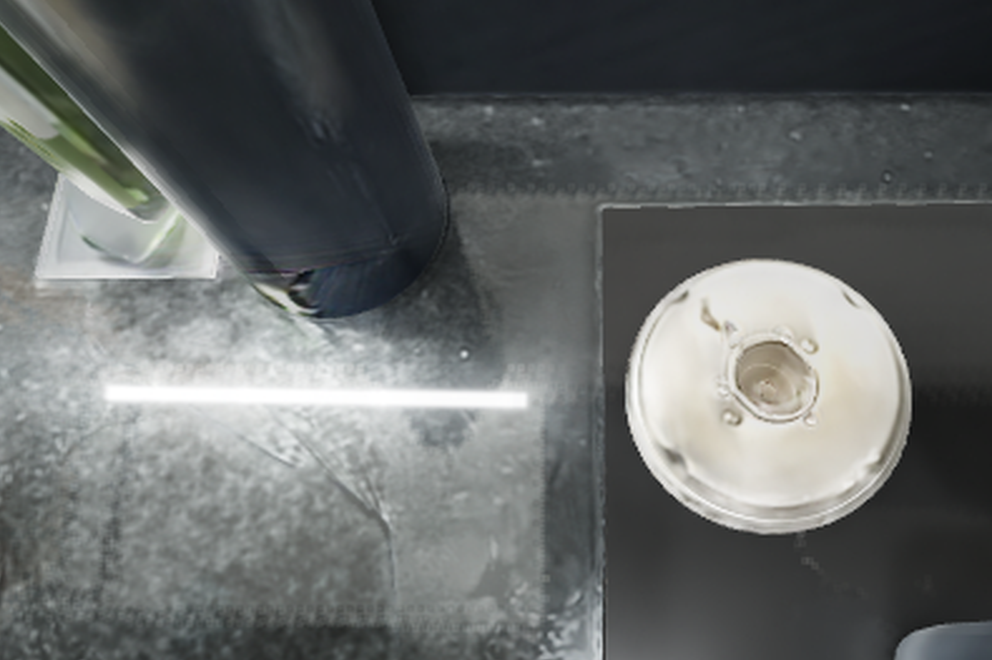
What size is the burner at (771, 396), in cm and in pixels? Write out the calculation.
Real size ≈ 13.1 cm
Edges: (625, 396), (911, 396)
Size in the image = 911 − 625 = 286 px
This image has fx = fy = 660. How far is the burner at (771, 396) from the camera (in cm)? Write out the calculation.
Distance from the camera = focal length × real size / size in the image = 660 × 13.1 / 286 = 30.2 cm
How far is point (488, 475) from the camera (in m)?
0.318
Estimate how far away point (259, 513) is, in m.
0.318
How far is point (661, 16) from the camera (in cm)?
31.7
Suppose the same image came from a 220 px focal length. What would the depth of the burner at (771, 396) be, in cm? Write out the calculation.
Distance from the camera = focal length × real size / size in the image = 220 × 13.1 / 286 = 10.1 cm
